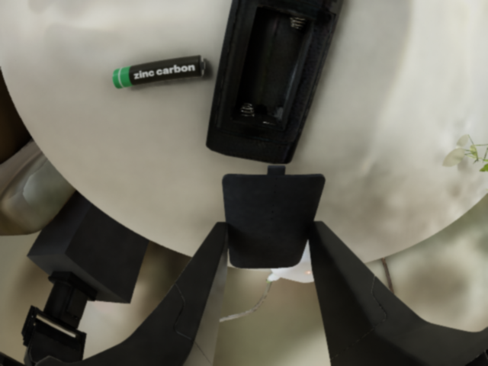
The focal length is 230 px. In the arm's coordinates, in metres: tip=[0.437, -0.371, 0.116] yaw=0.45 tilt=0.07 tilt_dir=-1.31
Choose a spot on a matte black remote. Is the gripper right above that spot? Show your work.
Matte black remote: at (272, 69)
Going straight down, the gripper lands at: (261, 163)
Error right in the image ≈ 0.002 m
Error up in the image ≈ 0.055 m
Image right, in the arm's axes = (cos(yaw), sin(yaw)) = (cos(0.45), sin(0.45)) = (0.900, 0.435)
Image up, in the arm's axes = (-sin(yaw), cos(yaw)) = (-0.435, 0.900)
Move = error right × image right + error up × image up = 0.002 × (0.900, 0.435) + 0.055 × (-0.435, 0.900) = (-0.022, 0.050) m
Goal = tip + move = (0.437, -0.371) + (-0.022, 0.050) = (0.415, -0.321) m
Distance to move = √((-0.022)² + 0.050²) = 0.055 m
Lined up (within 0.02 m)? 0.055 ≥ 0.02, so no
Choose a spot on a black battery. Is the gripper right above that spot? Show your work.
Black battery: at (155, 72)
Going straight down, the gripper lands at: (261, 163)
Error right in the image ≈ -0.049 m
Error up in the image ≈ 0.057 m
Image right, in the arm's axes = (cos(yaw), sin(yaw)) = (cos(0.45), sin(0.45)) = (0.900, 0.435)
Image up, in the arm's axes = (-sin(yaw), cos(yaw)) = (-0.435, 0.900)
Move = error right × image right + error up × image up = -0.049 × (0.900, 0.435) + 0.057 × (-0.435, 0.900) = (-0.069, 0.030) m
Goal = tip + move = (0.437, -0.371) + (-0.069, 0.030) = (0.368, -0.341) m
Distance to move = √((-0.069)² + 0.030²) = 0.075 m
Lined up (within 0.02 m)? 0.075 ≥ 0.02, so no
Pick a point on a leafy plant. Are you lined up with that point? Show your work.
Leafy plant: at (452, 158)
Going straight down, the gripper lands at: (261, 163)
Error right in the image ≈ 0.119 m
Error up in the image ≈ 0.023 m
Image right, in the arm's axes = (cos(yaw), sin(yaw)) = (cos(0.45), sin(0.45)) = (0.900, 0.435)
Image up, in the arm's axes = (-sin(yaw), cos(yaw)) = (-0.435, 0.900)
Move = error right × image right + error up × image up = 0.119 × (0.900, 0.435) + 0.023 × (-0.435, 0.900) = (0.097, 0.072) m
Goal = tip + move = (0.437, -0.371) + (0.097, 0.072) = (0.534, -0.299) m
Distance to move = √(0.097² + 0.072²) = 0.121 m
Lined up (within 0.02 m)? 0.121 ≥ 0.02, so no
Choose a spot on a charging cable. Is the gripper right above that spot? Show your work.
Charging cable: at (274, 277)
Going straight down, the gripper lands at: (261, 163)
Error right in the image ≈ 0.019 m
Error up in the image ≈ -0.124 m
Image right, in the arm's axes = (cos(yaw), sin(yaw)) = (cos(0.45), sin(0.45)) = (0.900, 0.435)
Image up, in the arm's axes = (-sin(yaw), cos(yaw)) = (-0.435, 0.900)
Move = error right × image right + error up × image up = 0.019 × (0.900, 0.435) + (-0.124) × (-0.435, 0.900) = (0.071, -0.103) m
Goal = tip + move = (0.437, -0.371) + (0.071, -0.103) = (0.508, -0.474) m
Distance to move = √(0.071² + (-0.103)²) = 0.125 m
Lined up (within 0.02 m)? 0.125 ≥ 0.02, so no
